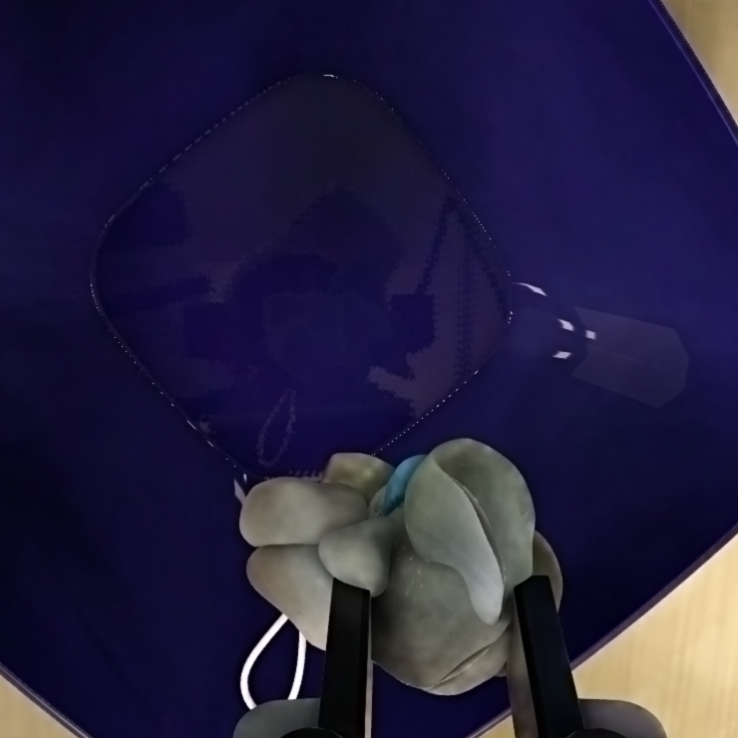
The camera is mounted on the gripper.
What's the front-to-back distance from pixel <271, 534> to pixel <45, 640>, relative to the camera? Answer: Around 47 mm, I think.
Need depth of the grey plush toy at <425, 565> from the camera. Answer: It's about 153 mm away.
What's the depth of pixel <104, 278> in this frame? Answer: Somewhere near 255 mm.
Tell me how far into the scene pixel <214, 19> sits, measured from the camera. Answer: Close to 219 mm.
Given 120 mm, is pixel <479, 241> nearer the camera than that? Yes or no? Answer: No.
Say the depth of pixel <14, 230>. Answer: About 233 mm.
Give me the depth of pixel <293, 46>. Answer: It's about 237 mm away.
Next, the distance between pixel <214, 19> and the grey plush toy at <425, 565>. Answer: Somewhere around 145 mm.
